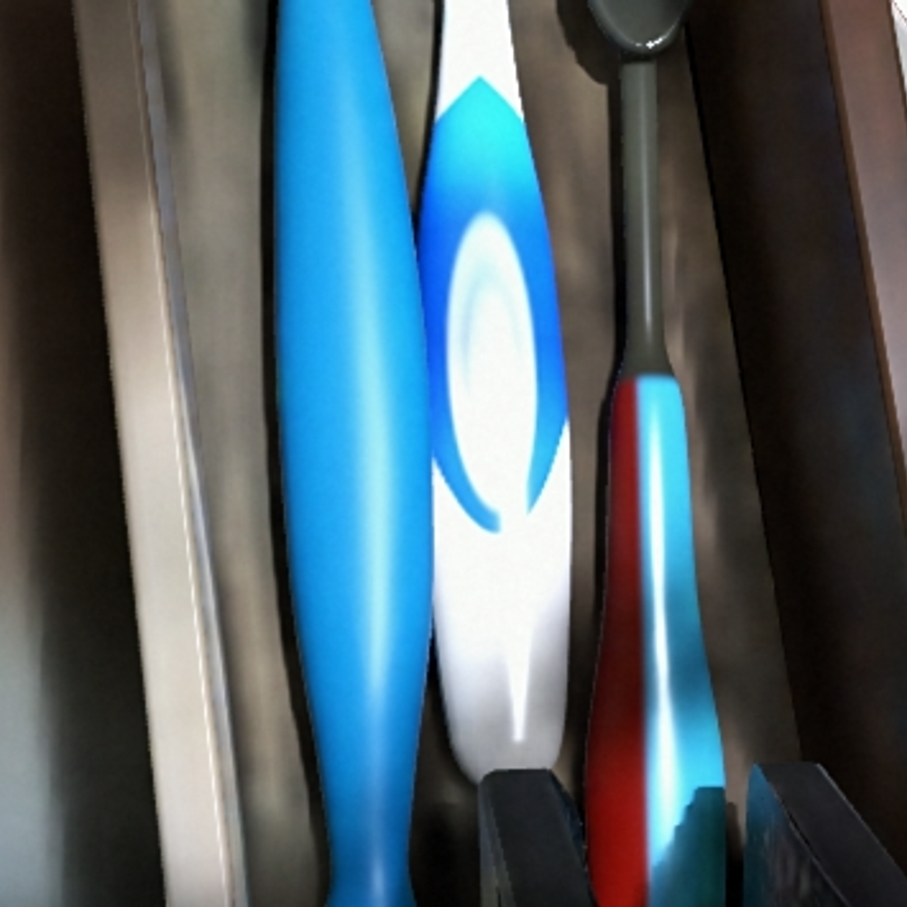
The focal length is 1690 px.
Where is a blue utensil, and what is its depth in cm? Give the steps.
Location: (376, 517)
Edges: (284, 510), (434, 502)
Size in pixels = √((434 - 284)² + (510 - 502)²) = 150 px
Physical size ≈ 1.6 cm
Distance from the camera = focal length · physical size / size in pixels = 1690 · 1.6 / 150 = 18.0 cm
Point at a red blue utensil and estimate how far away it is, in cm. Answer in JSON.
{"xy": [634, 767], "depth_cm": 17.5}
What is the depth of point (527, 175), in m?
0.18
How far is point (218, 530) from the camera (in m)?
0.18
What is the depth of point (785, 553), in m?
0.19
